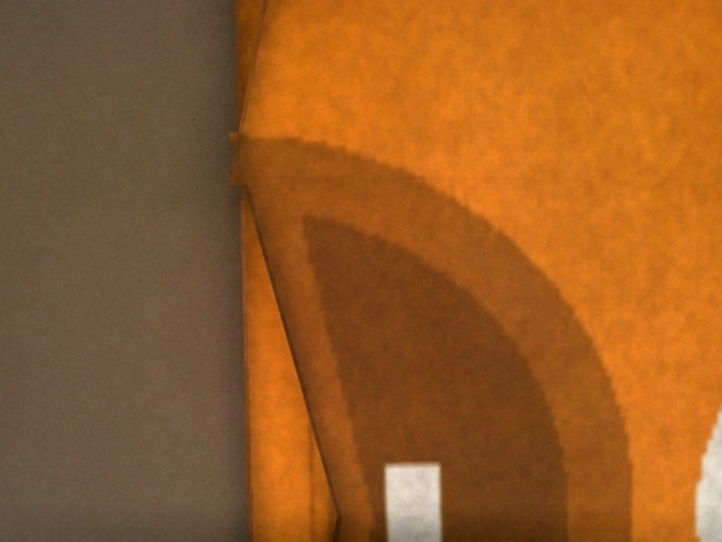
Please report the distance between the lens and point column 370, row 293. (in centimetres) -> 18.4 centimetres.
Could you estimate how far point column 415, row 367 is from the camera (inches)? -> 7.4 inches.
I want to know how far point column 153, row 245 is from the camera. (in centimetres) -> 19.4 centimetres.
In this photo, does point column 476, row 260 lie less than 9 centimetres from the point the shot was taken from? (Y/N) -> N.
